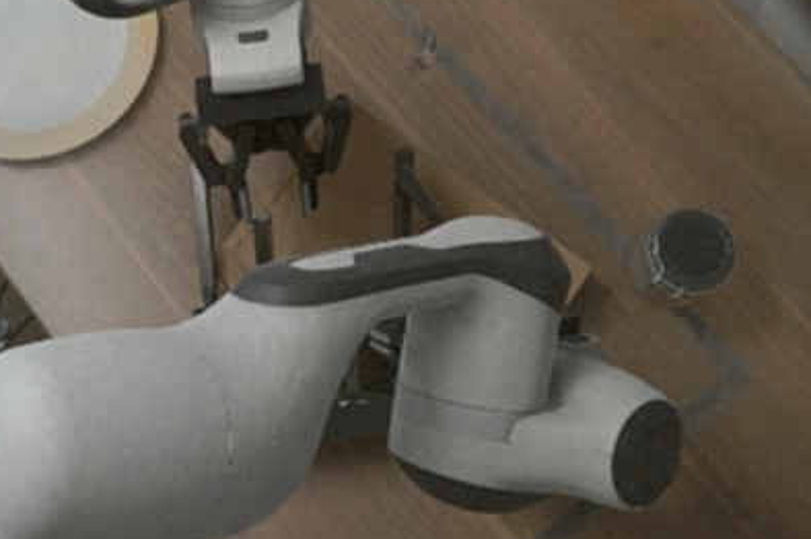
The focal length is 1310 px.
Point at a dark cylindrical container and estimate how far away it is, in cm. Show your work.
Position in the image: (698, 254)
Endpoints: (630, 268), (734, 244)
Span in pixels = √((734 − 630)² + (268 − 244)²) = 107 px
Real span ≈ 10.2 cm
Depth = focal length × real span / span in pixels = 1310 × 10.2 / 107 = 124.9 cm
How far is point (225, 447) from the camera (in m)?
0.623
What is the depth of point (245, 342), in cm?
66.5
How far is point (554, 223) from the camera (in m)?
1.256
